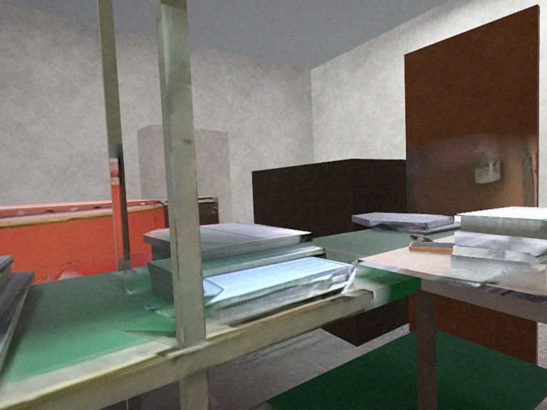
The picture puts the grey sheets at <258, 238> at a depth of 83.6 cm.
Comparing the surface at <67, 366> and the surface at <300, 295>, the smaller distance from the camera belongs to the surface at <67, 366>.
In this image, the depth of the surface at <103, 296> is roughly 69.5 cm.
